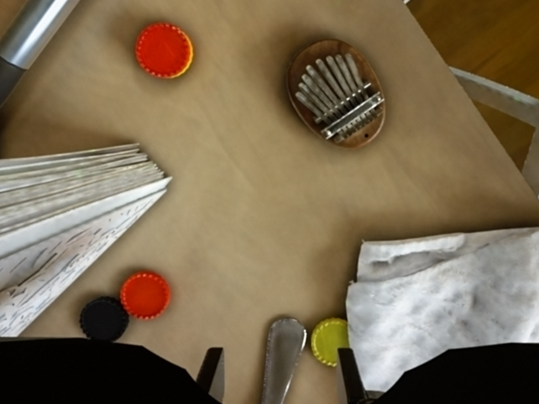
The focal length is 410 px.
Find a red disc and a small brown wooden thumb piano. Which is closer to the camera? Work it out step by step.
Red disc: pixel (153, 295), depth ≈ 27.4 cm
Small brown wooden thumb piano: pixel (330, 68), depth ≈ 24.5 cm
Comparison: 24.5 < 27.4
Closer to the camera: small brown wooden thumb piano
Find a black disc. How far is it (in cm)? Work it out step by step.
Location: (113, 321)
Edge pixels: (80, 314), (129, 321)
Size in pixels = sqrt((129 - 80)^2 + (321 - 314)^2) = 49 px
Physical size ≈ 3.2 cm
Distance = focal length * physical size / size in pixels = 410 * 3.2 / 49 = 26.8 cm
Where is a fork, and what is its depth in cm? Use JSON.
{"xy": [283, 336], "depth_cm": 27.8}
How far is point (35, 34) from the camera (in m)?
0.23
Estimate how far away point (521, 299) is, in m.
0.24
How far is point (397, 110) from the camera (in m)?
0.26
